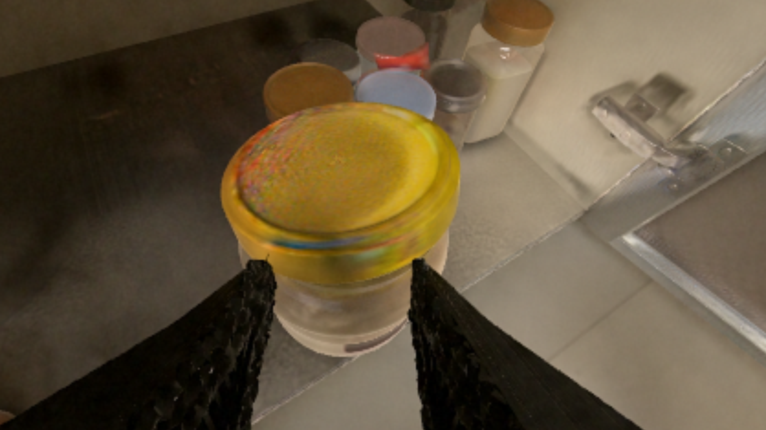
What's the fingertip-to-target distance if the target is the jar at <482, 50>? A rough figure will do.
From the end effector fingertips to the jar at <482, 50> it is 31 cm.
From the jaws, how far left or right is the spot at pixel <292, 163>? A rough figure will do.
The side offset from the fingertips to the spot at pixel <292, 163> works out to 3 cm left.
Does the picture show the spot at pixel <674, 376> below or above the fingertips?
The spot at pixel <674, 376> appears below the fingertips in the picture.
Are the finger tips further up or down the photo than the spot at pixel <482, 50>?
In the photo, the finger tips appear further down.
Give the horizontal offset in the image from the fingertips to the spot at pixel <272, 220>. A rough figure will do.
Centering the tool tip on the spot at pixel <272, 220> calls for a sideways translation of 3 cm left.
